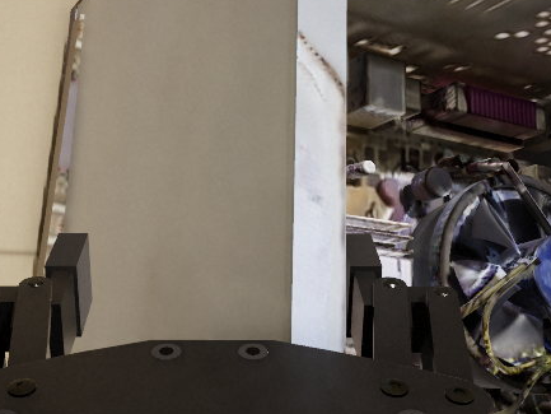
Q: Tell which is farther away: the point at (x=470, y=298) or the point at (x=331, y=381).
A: point at (x=470, y=298)
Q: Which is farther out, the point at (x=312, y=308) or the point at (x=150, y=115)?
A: point at (x=150, y=115)
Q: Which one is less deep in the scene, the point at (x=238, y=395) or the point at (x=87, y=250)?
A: point at (x=238, y=395)
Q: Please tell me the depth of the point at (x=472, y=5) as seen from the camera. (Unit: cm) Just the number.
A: 34.5
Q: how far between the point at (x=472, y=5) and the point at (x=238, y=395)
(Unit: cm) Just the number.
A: 24.5
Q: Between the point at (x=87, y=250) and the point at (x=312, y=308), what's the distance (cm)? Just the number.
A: 5.9
